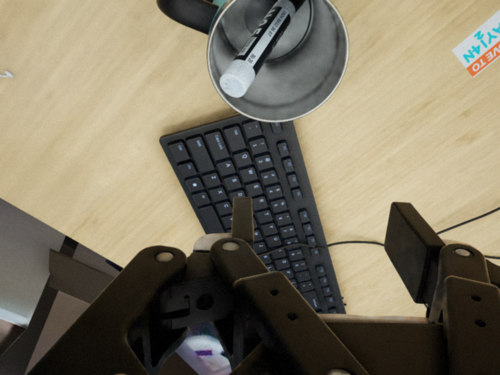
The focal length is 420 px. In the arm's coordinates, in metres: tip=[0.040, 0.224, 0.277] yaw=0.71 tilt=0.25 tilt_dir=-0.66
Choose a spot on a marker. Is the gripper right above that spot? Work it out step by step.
Marker: pixel (275, 29)
Where the gripper would land: (270, 43)
Error right in the image ≈ -0.003 m
Error up in the image ≈ 0.027 m
Image right, in the arm's axes = (cos(yaw), sin(yaw)) = (cos(0.71), sin(0.71)) = (0.758, 0.652)
Image up, in the arm's axes = (-sin(yaw), cos(yaw)) = (-0.652, 0.758)
Move = error right · image right + error up · image up = -0.003 · (0.758, 0.652) + 0.027 · (-0.652, 0.758) = (-0.020, 0.019) m
New position = tip + move = (0.040, 0.224) + (-0.020, 0.019) = (0.020, 0.243) m
Distance to move = √((-0.020)² + 0.019²) = 0.028 m
Lined up (within 0.02 m)? 0.028 ≥ 0.02, so no
